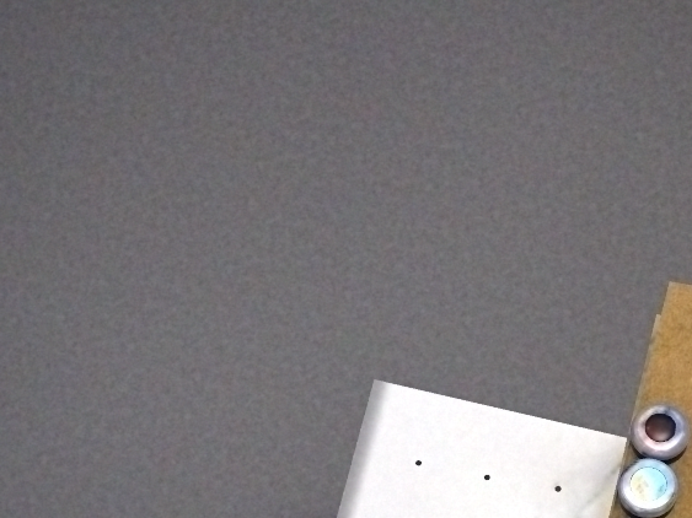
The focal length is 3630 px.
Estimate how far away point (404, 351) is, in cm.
587.5
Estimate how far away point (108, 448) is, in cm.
580.0
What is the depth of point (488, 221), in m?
5.978
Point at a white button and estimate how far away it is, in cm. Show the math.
Location: (649, 514)
Edges: (618, 490), (677, 490)
Apparent size = 677 - 618 = 59 px
True size: about 7.1 cm
Distance from the camera = focal length * true size / apparent size = 3630 * 7.1 / 59 = 436.8 cm
